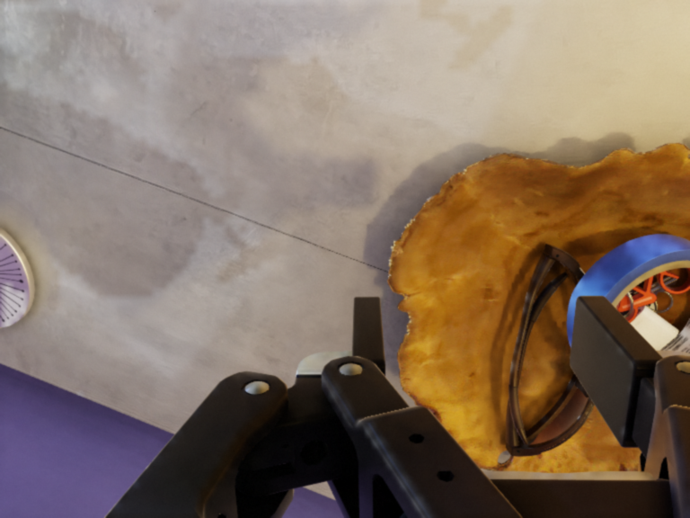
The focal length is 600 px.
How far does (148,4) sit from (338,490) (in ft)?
1.189

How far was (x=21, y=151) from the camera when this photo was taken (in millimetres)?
453

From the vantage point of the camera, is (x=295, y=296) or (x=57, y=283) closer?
(x=295, y=296)

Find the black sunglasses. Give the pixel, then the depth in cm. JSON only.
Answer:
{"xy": [563, 425], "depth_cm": 38.5}

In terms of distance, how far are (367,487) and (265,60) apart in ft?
1.097

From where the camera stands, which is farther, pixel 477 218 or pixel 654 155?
pixel 477 218

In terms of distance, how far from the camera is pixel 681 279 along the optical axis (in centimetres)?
37.0

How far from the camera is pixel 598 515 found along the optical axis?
0.085m

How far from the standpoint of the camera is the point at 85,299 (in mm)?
495

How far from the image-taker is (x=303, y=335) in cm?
46.1

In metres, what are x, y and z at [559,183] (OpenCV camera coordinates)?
(0.118, -0.042, 0.333)

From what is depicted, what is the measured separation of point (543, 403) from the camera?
16.25 inches

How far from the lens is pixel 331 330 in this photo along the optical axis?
1.488ft

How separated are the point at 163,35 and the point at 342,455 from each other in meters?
0.352

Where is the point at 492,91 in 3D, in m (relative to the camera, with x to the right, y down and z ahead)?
(0.089, -0.100, 0.362)

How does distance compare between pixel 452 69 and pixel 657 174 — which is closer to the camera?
pixel 657 174

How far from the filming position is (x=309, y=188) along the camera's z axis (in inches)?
16.25

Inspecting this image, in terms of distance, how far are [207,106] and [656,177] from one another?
279 millimetres
